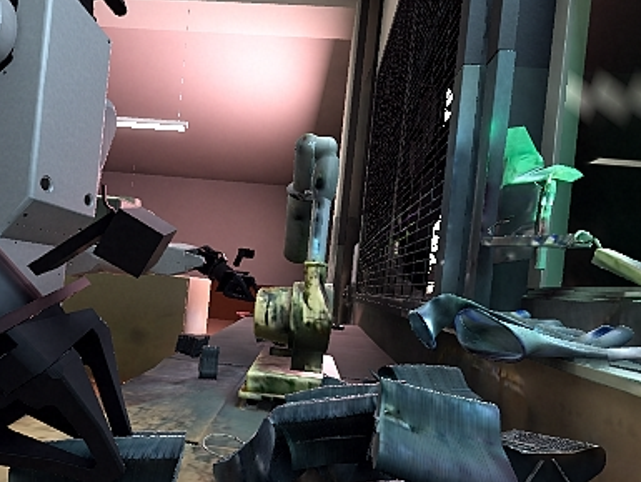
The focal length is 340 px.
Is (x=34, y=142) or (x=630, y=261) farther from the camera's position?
(x=34, y=142)

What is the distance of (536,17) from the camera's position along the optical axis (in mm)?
687

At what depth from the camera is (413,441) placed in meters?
0.208

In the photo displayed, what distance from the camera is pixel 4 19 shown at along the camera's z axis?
1.963ft

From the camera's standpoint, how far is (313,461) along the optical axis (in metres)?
0.292

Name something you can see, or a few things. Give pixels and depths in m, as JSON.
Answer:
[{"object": "stained yellow-green machine", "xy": [290, 311], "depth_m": 0.568}]

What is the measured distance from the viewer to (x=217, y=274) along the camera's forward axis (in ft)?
2.989

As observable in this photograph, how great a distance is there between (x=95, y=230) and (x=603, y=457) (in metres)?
0.353

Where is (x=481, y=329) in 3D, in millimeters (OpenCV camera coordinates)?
(189, 113, 417)

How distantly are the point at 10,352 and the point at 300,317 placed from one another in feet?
1.479

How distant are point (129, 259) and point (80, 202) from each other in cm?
71.9

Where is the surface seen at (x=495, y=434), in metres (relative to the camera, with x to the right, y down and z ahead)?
(0.110, 0.127, 0.213)

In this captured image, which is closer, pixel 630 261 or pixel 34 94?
pixel 630 261

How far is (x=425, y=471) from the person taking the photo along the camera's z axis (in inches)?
7.50

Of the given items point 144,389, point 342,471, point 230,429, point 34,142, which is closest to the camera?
point 342,471

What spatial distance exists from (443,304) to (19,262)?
771mm

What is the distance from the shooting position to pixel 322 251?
1.915 feet

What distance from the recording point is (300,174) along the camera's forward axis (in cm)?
63.5
